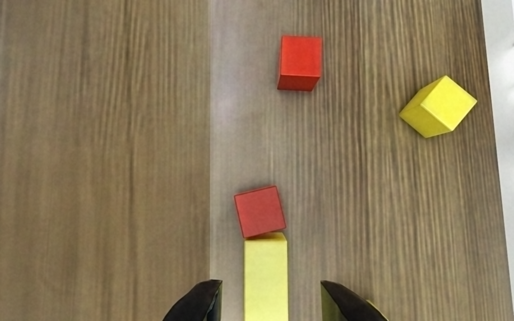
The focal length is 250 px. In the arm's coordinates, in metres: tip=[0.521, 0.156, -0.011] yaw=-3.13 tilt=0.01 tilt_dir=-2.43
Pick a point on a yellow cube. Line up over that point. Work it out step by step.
Yellow cube: pixel (445, 103)
Spot straight below the gripper: (268, 283)
Offset right in the picture ≈ 0.123 m
Offset up in the picture ≈ 0.120 m
Picture right, in the arm's axes = (cos(yaw), sin(yaw)) = (cos(-3.13), sin(-3.13)) = (-1.000, -0.012)
Picture up, in the arm's axes = (-sin(yaw), cos(yaw)) = (0.012, -1.000)
Move = offset right * picture right + offset up * picture up = 0.123 * (-1.000, -0.012) + 0.120 * (0.012, -1.000) = (-0.122, -0.121) m
Goal = tip + move = (0.521, 0.156) + (-0.122, -0.121) = (0.399, 0.035) m
Length of the move = sqrt((-0.122)^2 + (-0.121)^2) = 0.172 m
Lined up before moving (within 0.02 m)? 0.172 >= 0.02, so no
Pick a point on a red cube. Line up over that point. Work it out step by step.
Red cube: pixel (270, 218)
Spot straight below the gripper: (268, 283)
Offset right in the picture ≈ 0.001 m
Offset up in the picture ≈ 0.042 m
Picture right, in the arm's axes = (cos(yaw), sin(yaw)) = (cos(-3.13), sin(-3.13)) = (-1.000, -0.012)
Picture up, in the arm's axes = (-sin(yaw), cos(yaw)) = (0.012, -1.000)
Move = offset right * picture right + offset up * picture up = 0.001 * (-1.000, -0.012) + 0.042 * (0.012, -1.000) = (0.000, -0.042) m
Goal = tip + move = (0.521, 0.156) + (0.000, -0.042) = (0.521, 0.114) m
Length of the move = sqrt(0.000^2 + (-0.042)^2) = 0.042 m
Lined up before moving (within 0.02 m)? 0.042 >= 0.02, so no
